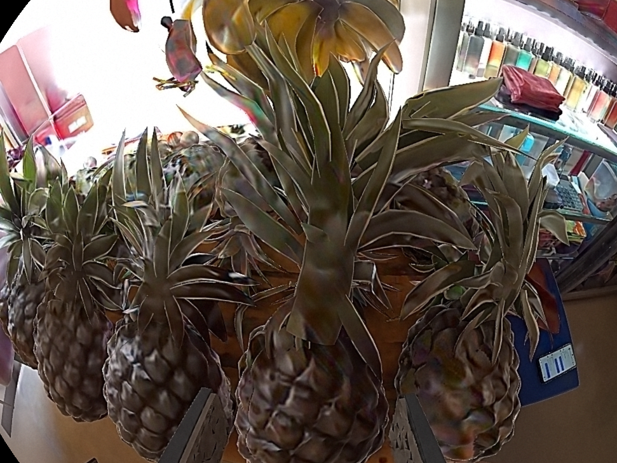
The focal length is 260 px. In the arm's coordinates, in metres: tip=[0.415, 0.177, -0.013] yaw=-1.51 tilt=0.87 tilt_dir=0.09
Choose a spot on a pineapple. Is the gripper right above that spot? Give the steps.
Pineapple: at (289, 406)
Where the gripper would land: (313, 416)
Offset right in the picture ≈ -0.012 m
Offset up in the picture ≈ 0.005 m
Picture right, in the arm's axes = (cos(yaw), sin(yaw)) = (cos(-1.51), sin(-1.51)) = (0.061, -0.998)
Picture up, in the arm's axes = (-sin(yaw), cos(yaw)) = (0.998, 0.061)
Move = offset right × picture right + offset up × picture up = -0.012 × (0.061, -0.998) + 0.005 × (0.998, 0.061) = (0.004, 0.012) m
Goal = tip + move = (0.415, 0.177) + (0.004, 0.012) = (0.419, 0.189) m
Distance to move = √(0.004² + 0.012²) = 0.013 m
Lined up (within 0.02 m)? 0.013 < 0.02, so yes
